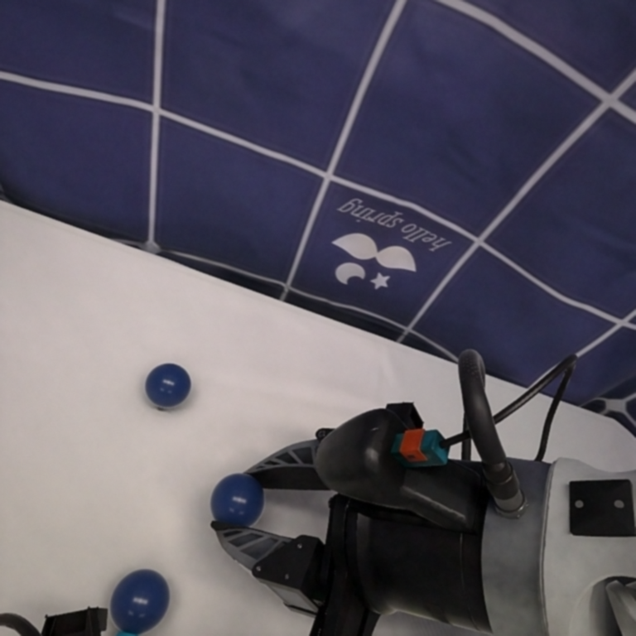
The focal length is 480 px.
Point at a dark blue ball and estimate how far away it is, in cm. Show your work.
Position in the image: (244, 490)
Opposite edges: (212, 493), (264, 504)
Span in the image = √((264 - 212)² + (504 - 493)²) = 53 px
Physical span ≈ 3.3 cm
Distance from the camera = focal length × physical span / span in the image = 480 × 3.3 / 53 = 29.9 cm
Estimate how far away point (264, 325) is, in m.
0.464
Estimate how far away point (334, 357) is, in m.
0.472
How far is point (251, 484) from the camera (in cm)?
30.1
